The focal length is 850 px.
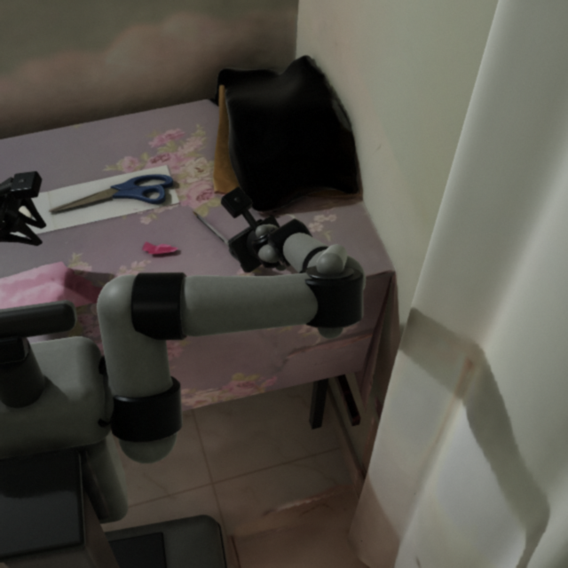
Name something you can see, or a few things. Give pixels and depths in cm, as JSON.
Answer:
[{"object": "blue handled scissors", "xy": [139, 193], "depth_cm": 170.6}]

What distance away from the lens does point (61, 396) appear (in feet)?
3.498

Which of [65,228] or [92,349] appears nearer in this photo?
[92,349]

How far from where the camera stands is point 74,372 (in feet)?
3.555

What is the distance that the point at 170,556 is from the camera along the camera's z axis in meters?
2.054

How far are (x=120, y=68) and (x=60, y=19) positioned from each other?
182mm

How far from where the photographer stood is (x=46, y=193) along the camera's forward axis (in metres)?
1.717

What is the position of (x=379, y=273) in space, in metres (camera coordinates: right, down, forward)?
(0.184, -0.020, 1.629)

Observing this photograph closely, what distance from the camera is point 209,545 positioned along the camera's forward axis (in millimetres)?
2074

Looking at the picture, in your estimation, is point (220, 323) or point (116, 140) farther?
point (116, 140)

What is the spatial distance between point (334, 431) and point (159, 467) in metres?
0.512

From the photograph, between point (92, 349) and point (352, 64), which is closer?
point (92, 349)

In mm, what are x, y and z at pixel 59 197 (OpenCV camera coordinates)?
(-454, -175, 1712)

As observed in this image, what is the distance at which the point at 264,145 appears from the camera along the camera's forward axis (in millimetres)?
1672

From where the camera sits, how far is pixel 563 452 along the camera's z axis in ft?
3.452

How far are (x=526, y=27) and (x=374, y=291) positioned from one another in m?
0.877

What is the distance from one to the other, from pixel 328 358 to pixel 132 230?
49.6 centimetres

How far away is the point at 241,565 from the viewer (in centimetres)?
224.6
